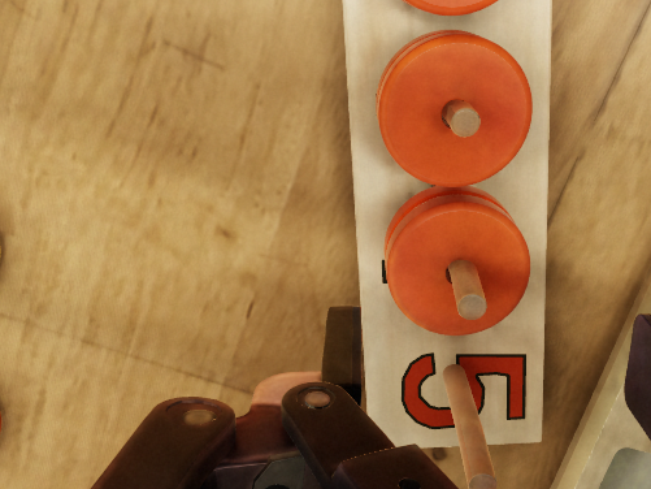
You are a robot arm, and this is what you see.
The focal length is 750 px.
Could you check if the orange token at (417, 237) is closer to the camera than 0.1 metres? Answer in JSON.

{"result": false}

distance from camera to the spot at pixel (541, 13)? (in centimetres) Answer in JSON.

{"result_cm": 18.9}

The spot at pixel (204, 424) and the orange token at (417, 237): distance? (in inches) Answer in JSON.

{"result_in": 3.6}

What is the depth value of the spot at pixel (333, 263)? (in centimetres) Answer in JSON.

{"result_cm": 22.7}

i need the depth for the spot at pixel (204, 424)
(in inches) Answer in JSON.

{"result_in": 4.4}

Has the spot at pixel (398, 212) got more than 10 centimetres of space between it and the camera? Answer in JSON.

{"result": true}

